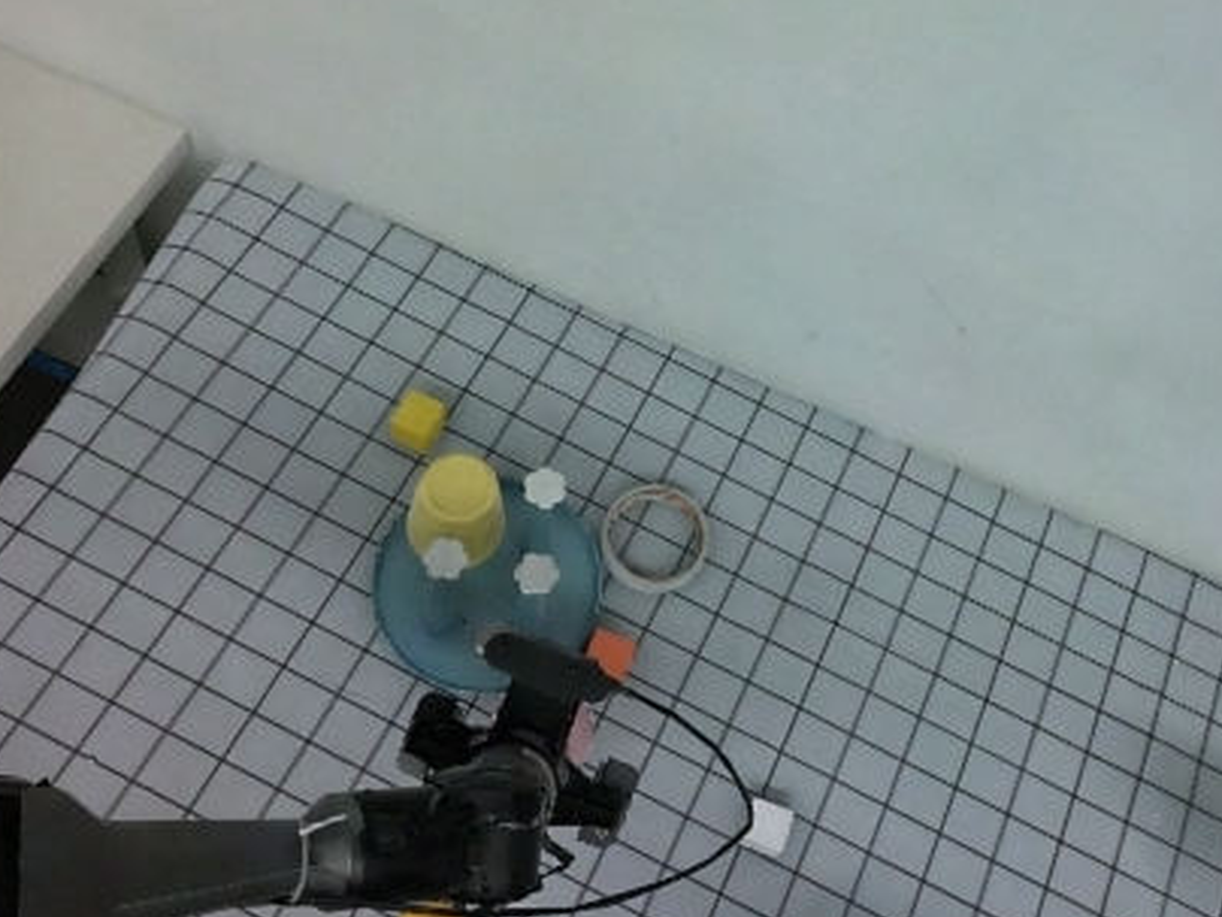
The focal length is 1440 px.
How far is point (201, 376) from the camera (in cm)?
121.5
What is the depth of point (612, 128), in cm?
110.7
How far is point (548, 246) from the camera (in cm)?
127.3
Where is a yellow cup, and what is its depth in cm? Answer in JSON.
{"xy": [440, 509], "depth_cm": 105.6}
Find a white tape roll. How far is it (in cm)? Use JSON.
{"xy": [660, 488], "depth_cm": 123.1}
